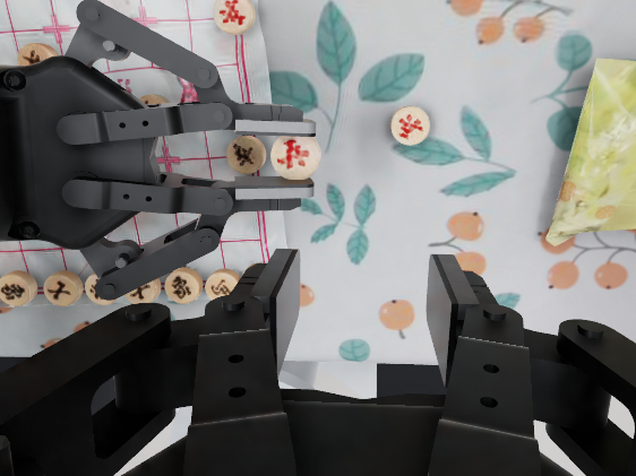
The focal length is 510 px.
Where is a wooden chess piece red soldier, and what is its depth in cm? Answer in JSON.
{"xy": [303, 163], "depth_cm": 25.4}
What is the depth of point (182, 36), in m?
0.326
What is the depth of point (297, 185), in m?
0.245
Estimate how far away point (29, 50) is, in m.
0.322
